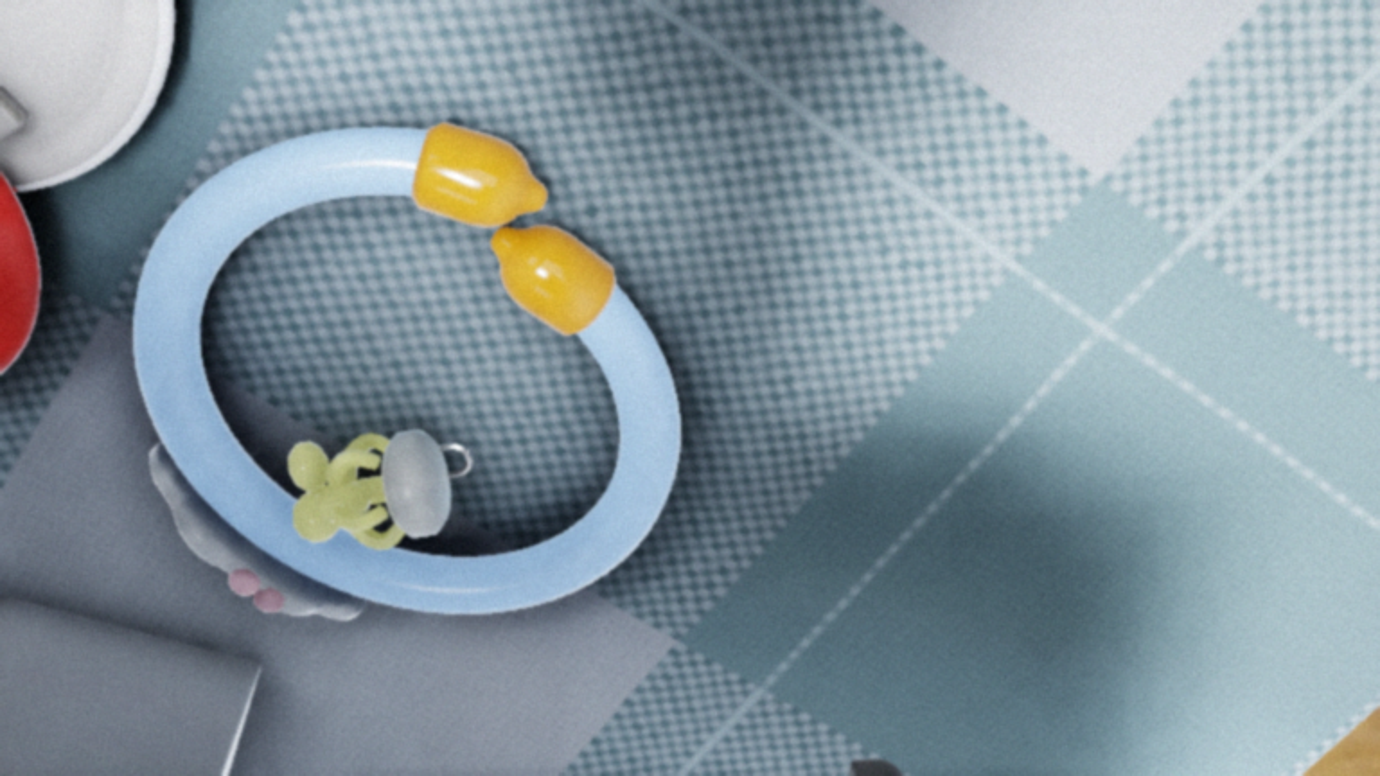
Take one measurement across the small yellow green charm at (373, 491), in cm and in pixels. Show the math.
Physical size ≈ 1.6 cm
Edge pixels: (300, 497), (449, 485)
Size in the image = sqrt((449 - 300)^2 + (497 - 485)^2) = 149 px
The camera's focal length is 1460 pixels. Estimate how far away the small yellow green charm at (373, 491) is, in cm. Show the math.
Distance = focal length * physical size / size in the image = 1460 * 1.6 / 149 = 15.7 cm
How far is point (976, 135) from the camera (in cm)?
15.1
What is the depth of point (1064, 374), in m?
0.165
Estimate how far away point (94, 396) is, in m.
0.162
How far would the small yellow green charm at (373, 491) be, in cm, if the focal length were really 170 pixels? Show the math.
Distance = focal length * physical size / size in the image = 170 * 1.6 / 149 = 1.8 cm
